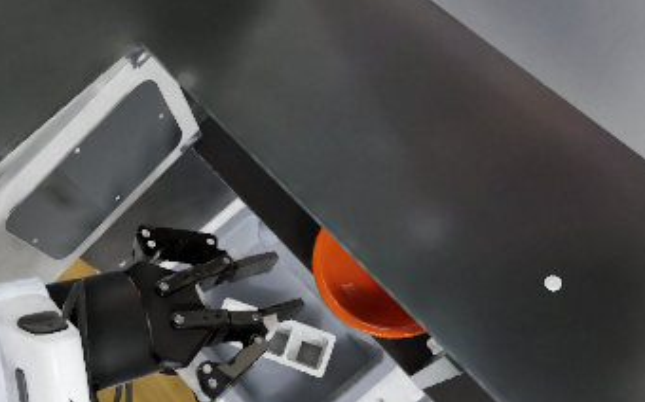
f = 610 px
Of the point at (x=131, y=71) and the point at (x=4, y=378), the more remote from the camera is the point at (x=131, y=71).
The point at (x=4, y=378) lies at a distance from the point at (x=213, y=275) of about 16.5 cm.
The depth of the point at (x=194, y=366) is 37.7 cm.
